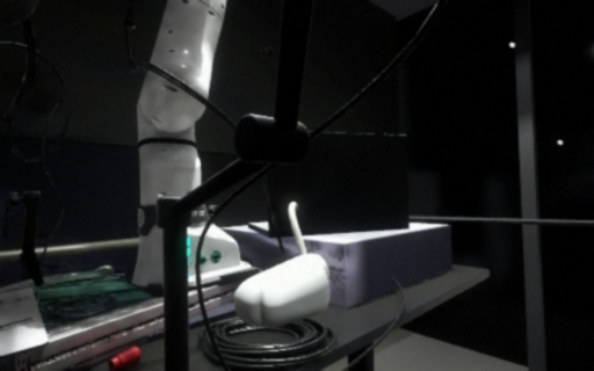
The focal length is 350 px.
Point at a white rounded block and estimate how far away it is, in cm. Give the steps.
Position in the image: (292, 300)
Endpoints: (235, 309), (329, 278)
Apparent span = √((329 - 235)² + (309 - 278)²) = 99 px
Physical span ≈ 15.2 cm
Depth = focal length × physical span / apparent span = 350 × 15.2 / 99 = 53.7 cm
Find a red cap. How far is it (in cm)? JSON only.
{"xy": [129, 358], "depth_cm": 43.9}
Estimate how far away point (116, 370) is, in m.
0.433
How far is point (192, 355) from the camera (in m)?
0.469
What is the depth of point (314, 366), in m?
0.448
